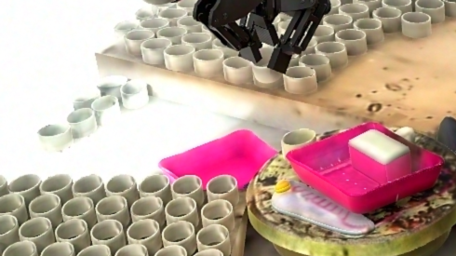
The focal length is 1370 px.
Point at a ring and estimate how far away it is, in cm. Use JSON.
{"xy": [296, 75], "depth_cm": 141.3}
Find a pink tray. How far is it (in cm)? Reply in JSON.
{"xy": [329, 168], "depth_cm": 123.0}
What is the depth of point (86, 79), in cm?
154.6
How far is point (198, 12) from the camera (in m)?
1.15
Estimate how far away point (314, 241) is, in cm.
115.1
